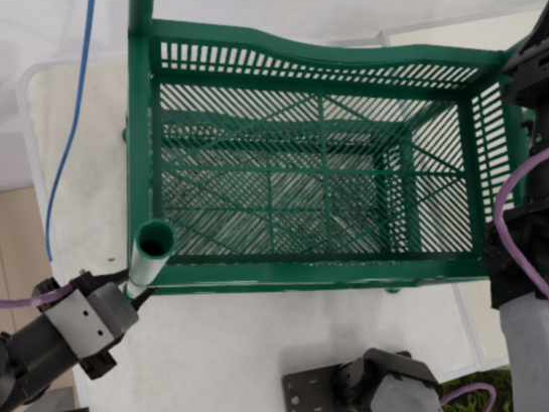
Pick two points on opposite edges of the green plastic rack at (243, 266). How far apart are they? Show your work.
Physical span ≈ 24.9 cm
Edges: (324, 46), (326, 291)
Span in the image = √((326 - 324)² + (291 - 46)²) = 245 px
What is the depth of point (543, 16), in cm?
47.4
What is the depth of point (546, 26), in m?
0.475
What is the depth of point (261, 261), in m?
0.518
